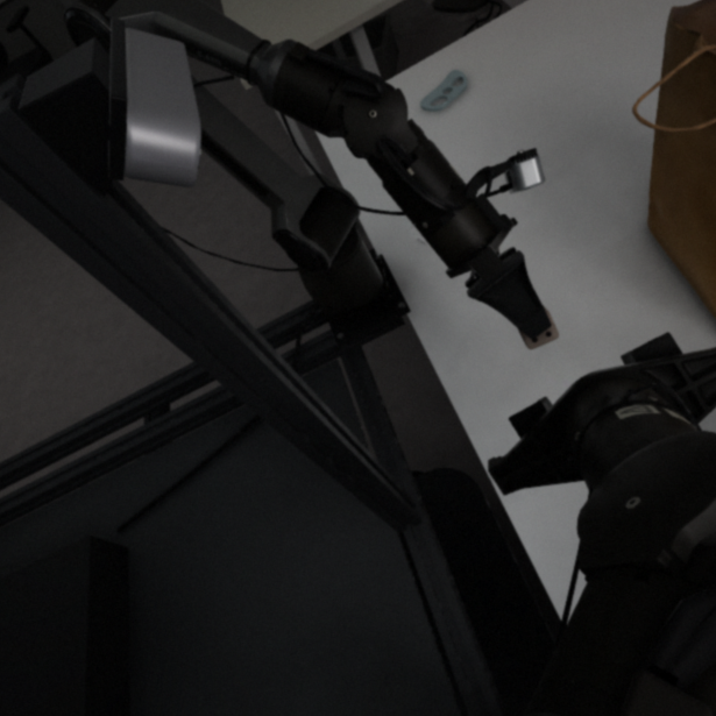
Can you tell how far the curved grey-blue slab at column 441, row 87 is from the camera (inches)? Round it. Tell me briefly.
It's roughly 38 inches from the lens.
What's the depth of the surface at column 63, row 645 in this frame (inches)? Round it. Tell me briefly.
Around 23 inches.
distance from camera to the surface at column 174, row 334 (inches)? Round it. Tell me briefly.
Close to 11 inches.
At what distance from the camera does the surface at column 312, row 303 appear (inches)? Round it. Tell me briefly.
About 32 inches.
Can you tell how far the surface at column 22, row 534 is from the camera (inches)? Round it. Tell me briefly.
Its depth is about 32 inches.
